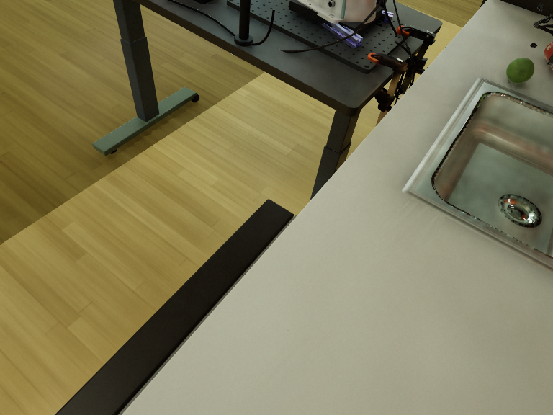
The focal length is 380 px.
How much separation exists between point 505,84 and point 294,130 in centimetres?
124.6

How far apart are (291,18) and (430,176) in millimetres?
628

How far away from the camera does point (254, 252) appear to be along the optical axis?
58.0 centimetres

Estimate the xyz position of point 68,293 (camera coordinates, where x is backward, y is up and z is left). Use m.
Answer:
(-1.385, -0.310, 0.751)

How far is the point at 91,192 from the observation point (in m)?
1.678

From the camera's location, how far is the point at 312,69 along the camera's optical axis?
3.065 ft

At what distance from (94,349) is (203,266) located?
95.6 centimetres

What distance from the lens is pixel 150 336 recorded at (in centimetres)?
48.6

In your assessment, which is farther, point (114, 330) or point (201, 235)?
point (201, 235)

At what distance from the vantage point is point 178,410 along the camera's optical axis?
422 millimetres

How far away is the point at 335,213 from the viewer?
61.8 cm

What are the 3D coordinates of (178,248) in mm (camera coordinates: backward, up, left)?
(-1547, -167, 393)

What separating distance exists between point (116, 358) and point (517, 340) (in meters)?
0.518

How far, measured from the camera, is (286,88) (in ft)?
7.596

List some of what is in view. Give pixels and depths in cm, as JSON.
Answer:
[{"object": "long black slab", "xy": [201, 290], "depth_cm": 53.2}, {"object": "green lime", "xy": [515, 76], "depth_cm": 89.7}]

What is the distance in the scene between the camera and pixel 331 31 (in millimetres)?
1011

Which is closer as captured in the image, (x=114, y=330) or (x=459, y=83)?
(x=459, y=83)

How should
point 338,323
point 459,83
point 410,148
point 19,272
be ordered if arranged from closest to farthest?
point 338,323 → point 410,148 → point 459,83 → point 19,272
